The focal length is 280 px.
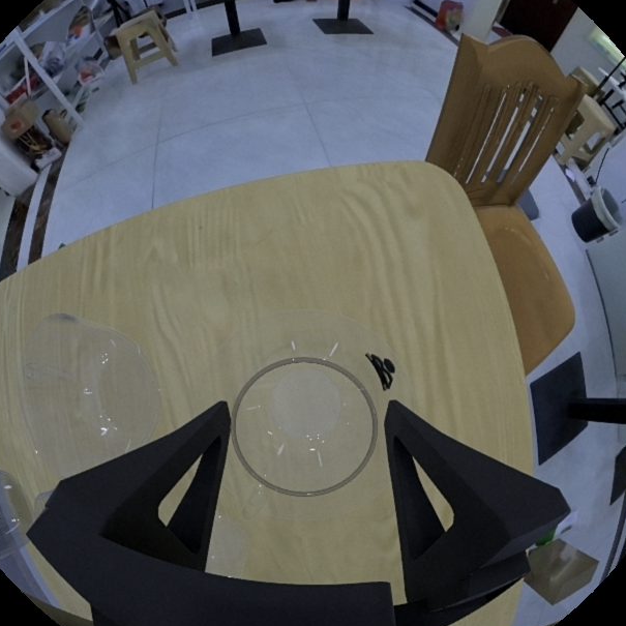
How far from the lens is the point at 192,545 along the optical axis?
0.07m

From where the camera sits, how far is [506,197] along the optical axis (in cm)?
56.3

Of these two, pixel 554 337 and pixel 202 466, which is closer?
pixel 202 466

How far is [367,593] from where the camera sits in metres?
0.03

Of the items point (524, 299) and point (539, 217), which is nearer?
point (524, 299)

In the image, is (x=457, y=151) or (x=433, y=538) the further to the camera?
(x=457, y=151)

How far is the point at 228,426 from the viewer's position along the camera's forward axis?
0.349 feet

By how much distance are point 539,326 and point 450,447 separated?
700mm

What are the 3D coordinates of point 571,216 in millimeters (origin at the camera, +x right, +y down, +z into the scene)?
(1546, -556, 1076)

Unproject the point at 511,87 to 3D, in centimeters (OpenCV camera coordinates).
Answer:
(34.6, -38.3, 27.6)

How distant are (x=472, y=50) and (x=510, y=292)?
0.52 m

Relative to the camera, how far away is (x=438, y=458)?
60 millimetres

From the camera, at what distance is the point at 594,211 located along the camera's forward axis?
34.35 inches

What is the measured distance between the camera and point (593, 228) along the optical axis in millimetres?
926

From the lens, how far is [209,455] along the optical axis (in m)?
0.09

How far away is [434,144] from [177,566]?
1.716ft

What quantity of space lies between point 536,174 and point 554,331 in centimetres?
39.4
